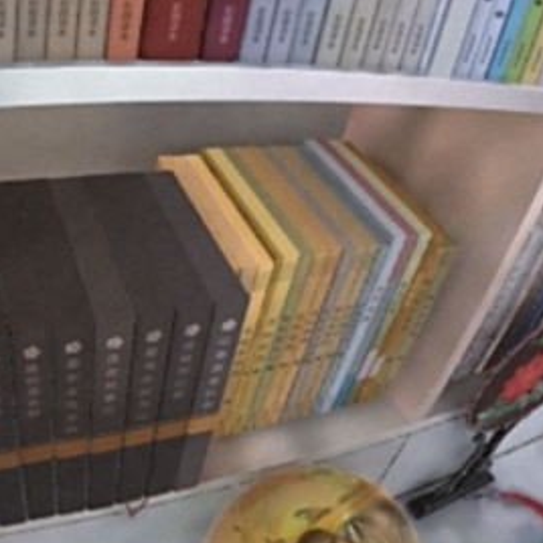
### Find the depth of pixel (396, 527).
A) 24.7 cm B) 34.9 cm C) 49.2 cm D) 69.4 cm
C

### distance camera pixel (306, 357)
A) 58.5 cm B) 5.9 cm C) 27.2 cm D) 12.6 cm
A

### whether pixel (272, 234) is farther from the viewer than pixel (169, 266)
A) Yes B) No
A

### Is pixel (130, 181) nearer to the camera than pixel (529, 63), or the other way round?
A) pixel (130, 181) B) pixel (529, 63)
B

